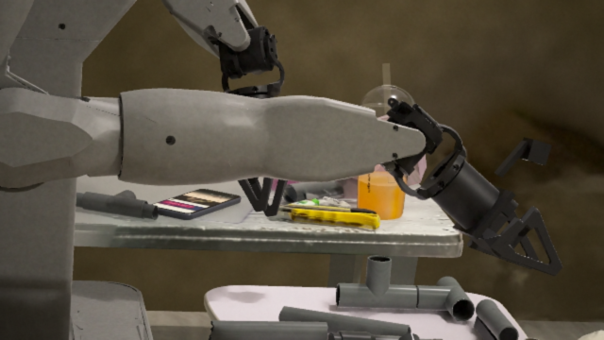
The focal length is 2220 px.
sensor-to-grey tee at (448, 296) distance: 2.9 metres.
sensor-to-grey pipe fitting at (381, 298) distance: 2.9 metres.
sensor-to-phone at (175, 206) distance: 3.2 metres.
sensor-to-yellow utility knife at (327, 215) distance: 3.2 metres.
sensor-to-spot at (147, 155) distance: 2.4 metres.
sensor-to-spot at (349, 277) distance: 3.6 metres.
